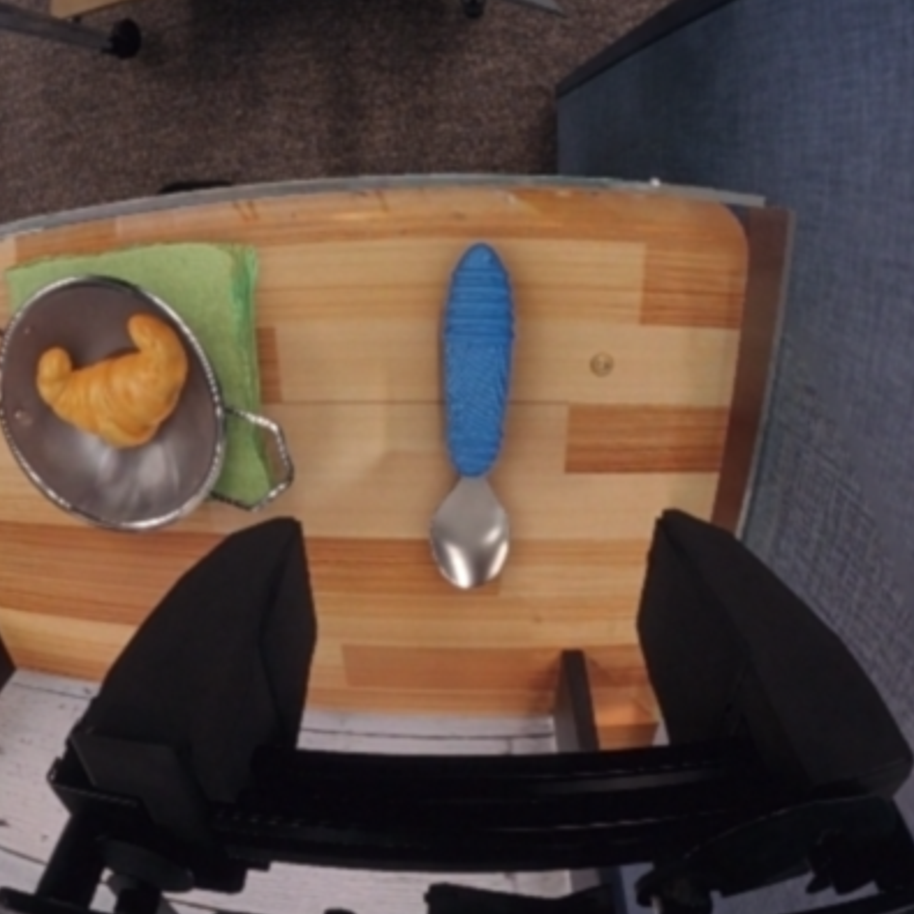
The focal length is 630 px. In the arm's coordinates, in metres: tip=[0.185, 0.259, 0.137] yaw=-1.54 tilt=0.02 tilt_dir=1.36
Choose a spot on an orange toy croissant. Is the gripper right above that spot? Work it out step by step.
Orange toy croissant: pixel (139, 392)
Where the gripper would land: (477, 366)
Gap right in the image ≈ -0.114 m
Gap up in the image ≈ -0.001 m
Image right, in the arm's axes = (cos(yaw), sin(yaw)) = (cos(-1.54), sin(-1.54)) = (0.031, -1.000)
Image up, in the arm's axes = (-sin(yaw), cos(yaw)) = (1.000, 0.031)
Move = gap right · image right + gap up · image up = -0.114 · (0.031, -1.000) + (-0.001) · (1.000, 0.031) = (-0.005, 0.114) m
New position = tip + move = (0.185, 0.259) + (-0.005, 0.114) = (0.180, 0.373) m
Length of the move = √((-0.005)² + 0.114²) = 0.114 m
Lined up (within 0.02 m)? 0.114 ≥ 0.02, so no
